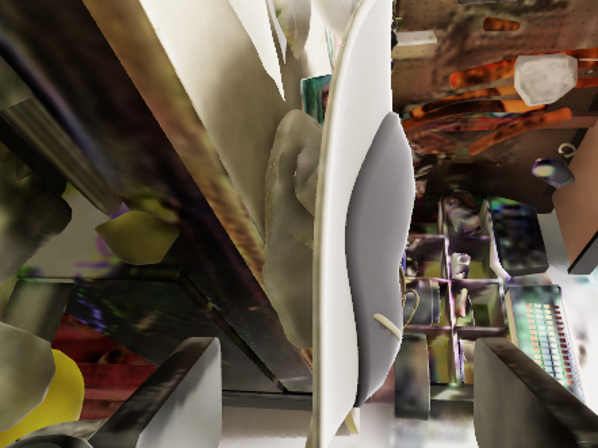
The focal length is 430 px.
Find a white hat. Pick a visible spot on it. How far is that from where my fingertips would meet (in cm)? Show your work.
Where the fingertips would meet: pixel (346, 379), depth ≈ 9.1 cm
White hat: pixel (348, 272), depth ≈ 21.5 cm
Forward = object depth - fingertip depth = 21.5 - 9.1 = 12.4 cm
Right of the fingertips ≈ 0.4 cm
Down from the fingertips ≈ -0.1 cm
Straight-line distance = √(forward² + right² + down²) = √(12.4² + 0.4² + (-0.1)²) = 12.4 cm
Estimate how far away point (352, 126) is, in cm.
20.2
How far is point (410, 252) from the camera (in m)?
1.166
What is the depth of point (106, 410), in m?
1.087
